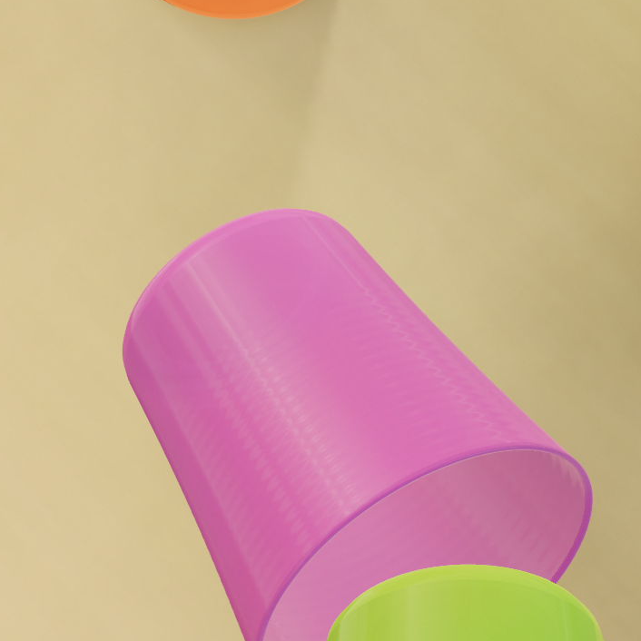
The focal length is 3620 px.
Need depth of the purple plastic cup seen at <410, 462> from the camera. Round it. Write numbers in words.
twenty-six inches
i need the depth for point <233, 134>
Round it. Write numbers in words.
thirty-one inches
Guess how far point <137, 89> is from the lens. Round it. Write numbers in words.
thirty-one inches
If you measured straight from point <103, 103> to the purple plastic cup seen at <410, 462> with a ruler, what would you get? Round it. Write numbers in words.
six inches
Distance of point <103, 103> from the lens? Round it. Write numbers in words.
thirty-one inches
